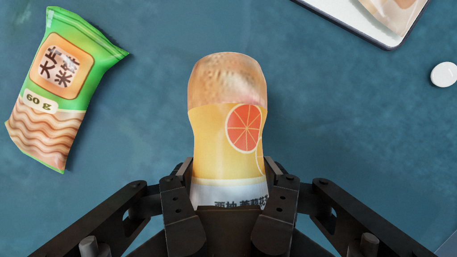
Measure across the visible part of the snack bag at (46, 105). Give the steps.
Physical size ≈ 19.1 cm
Endpoints: (21, 151), (91, 24)
Size in pixels = √((91 - 21)² + (151 - 24)²) = 145 px
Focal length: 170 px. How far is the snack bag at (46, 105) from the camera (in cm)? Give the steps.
Depth = focal length × physical size / size in pixels = 170 × 19.1 / 145 = 22.4 cm
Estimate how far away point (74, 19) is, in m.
0.202
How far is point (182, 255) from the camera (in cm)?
4.8
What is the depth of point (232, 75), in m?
0.115
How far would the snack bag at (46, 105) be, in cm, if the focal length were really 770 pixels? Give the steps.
Depth = focal length × physical size / size in pixels = 770 × 19.1 / 145 = 101.4 cm
